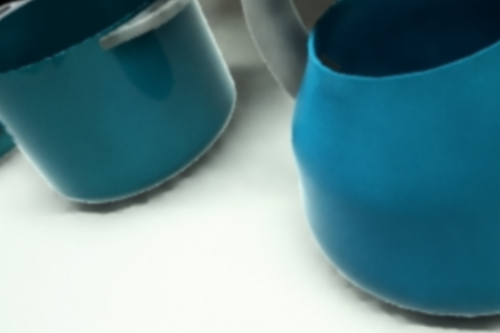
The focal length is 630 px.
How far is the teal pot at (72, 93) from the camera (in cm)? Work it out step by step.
Real size ≈ 10.2 cm
Edge pixels: (1, 126), (215, 43)
Apparent size = √((215 - 1)² + (126 - 43)²) = 230 px
Depth = focal length × real size / apparent size = 630 × 10.2 / 230 = 27.9 cm
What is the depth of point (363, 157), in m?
0.17
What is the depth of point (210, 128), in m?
0.30
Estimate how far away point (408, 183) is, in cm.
16.8
